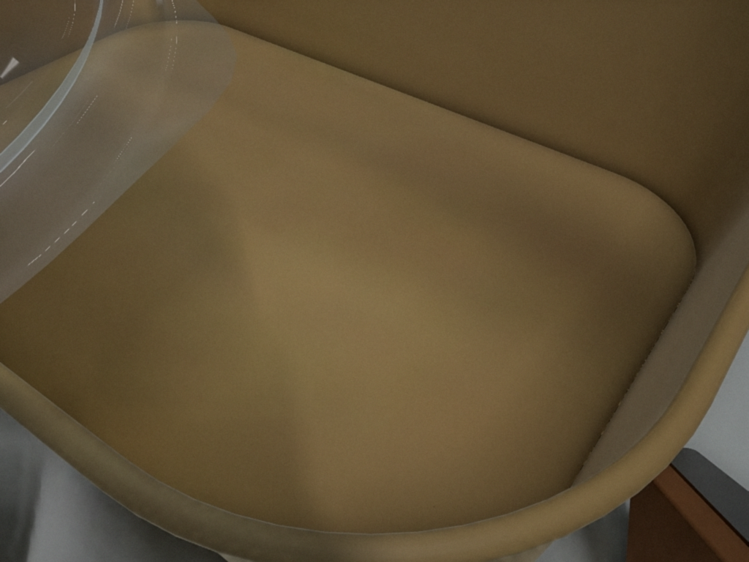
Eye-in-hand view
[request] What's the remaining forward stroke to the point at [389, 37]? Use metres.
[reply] about 0.089 metres
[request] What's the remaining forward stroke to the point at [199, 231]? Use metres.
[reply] about 0.050 metres
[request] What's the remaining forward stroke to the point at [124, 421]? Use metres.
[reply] about 0.019 metres
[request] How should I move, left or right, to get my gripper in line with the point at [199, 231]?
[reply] left
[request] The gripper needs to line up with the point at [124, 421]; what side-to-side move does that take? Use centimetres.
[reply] 2.7 centimetres to the left
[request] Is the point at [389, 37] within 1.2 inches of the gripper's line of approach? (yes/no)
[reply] no
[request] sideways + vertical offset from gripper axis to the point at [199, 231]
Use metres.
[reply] 0.024 metres to the left / 0.026 metres up
